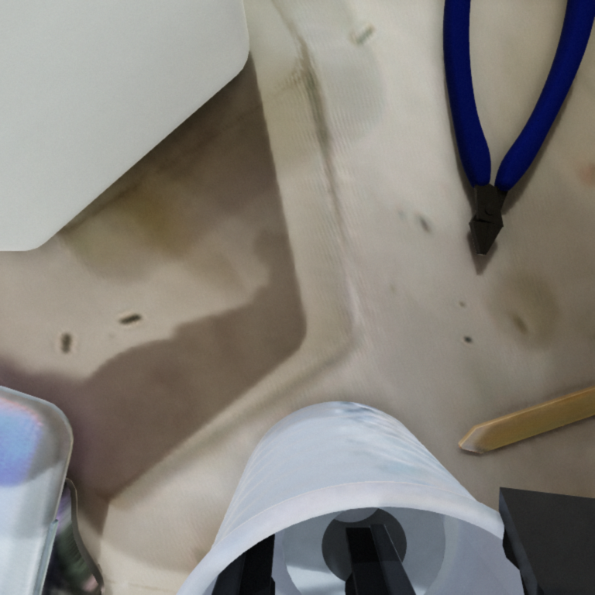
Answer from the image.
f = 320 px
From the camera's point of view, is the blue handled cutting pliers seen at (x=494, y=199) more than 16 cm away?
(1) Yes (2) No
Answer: 2
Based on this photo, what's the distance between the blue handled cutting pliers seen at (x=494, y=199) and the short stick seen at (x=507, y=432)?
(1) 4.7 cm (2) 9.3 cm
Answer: 2
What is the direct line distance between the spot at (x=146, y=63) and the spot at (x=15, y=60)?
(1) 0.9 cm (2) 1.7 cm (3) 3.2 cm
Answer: 3
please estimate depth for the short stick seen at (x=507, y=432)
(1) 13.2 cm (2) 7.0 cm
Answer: 1
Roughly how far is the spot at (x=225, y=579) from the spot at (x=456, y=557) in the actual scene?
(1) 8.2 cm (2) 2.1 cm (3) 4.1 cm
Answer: 1
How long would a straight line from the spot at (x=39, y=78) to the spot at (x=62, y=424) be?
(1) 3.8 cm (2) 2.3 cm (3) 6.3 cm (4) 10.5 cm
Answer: 4
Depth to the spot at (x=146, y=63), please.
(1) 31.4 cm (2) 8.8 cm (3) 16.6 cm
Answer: 2
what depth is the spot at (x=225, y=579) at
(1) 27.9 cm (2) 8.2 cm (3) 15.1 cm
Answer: 2
